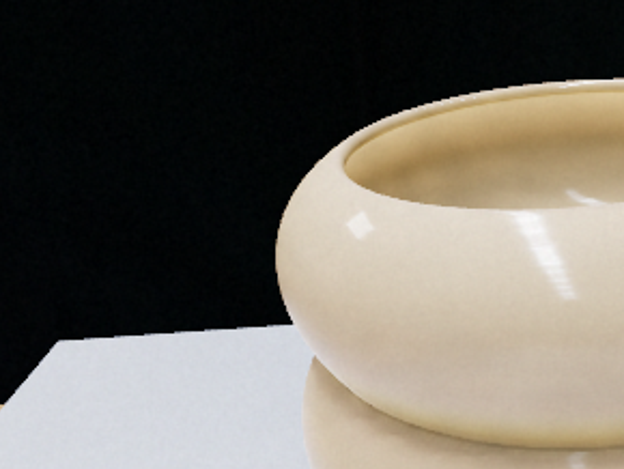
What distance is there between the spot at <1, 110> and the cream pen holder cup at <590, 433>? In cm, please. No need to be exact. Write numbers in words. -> One hundred fourteen centimetres.
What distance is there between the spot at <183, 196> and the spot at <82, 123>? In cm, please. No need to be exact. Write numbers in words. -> Fourteen centimetres.
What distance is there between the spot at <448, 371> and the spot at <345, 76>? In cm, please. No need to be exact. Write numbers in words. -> Ninety-nine centimetres.
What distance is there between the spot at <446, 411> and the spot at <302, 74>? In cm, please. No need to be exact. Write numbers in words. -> Ninety-eight centimetres.
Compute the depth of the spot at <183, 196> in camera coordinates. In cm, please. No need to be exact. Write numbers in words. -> One hundred seventeen centimetres.
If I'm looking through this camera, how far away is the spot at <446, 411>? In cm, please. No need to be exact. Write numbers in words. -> Fifteen centimetres.
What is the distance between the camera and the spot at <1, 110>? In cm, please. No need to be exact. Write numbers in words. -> One hundred twenty centimetres.
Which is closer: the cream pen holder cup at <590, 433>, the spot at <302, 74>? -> The cream pen holder cup at <590, 433>.
